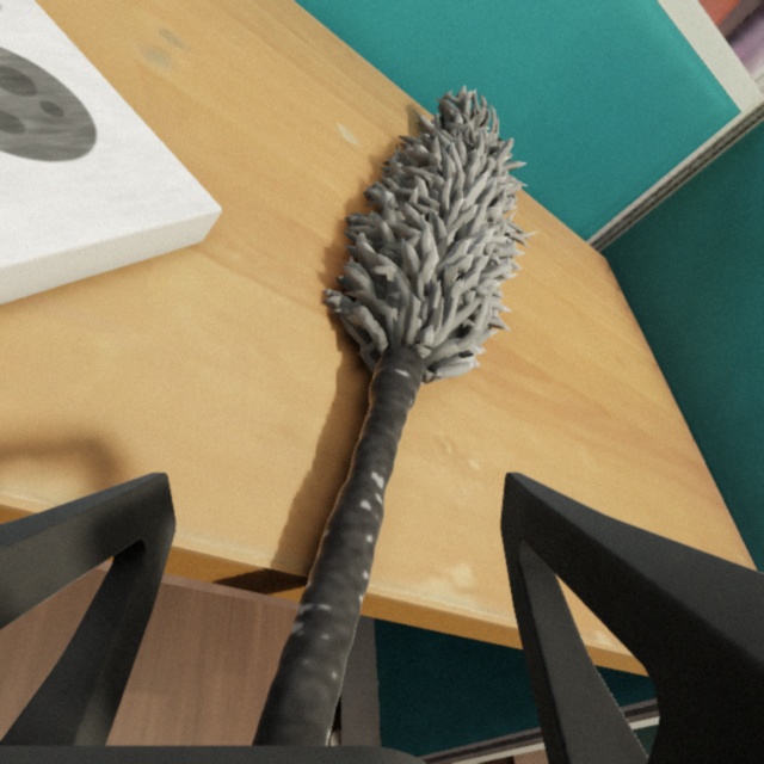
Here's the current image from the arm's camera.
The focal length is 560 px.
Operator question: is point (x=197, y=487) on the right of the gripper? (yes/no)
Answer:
No
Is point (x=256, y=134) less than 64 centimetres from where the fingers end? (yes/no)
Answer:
Yes
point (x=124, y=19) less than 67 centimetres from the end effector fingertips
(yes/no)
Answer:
Yes
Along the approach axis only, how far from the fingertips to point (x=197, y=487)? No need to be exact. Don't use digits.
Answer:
Eight centimetres
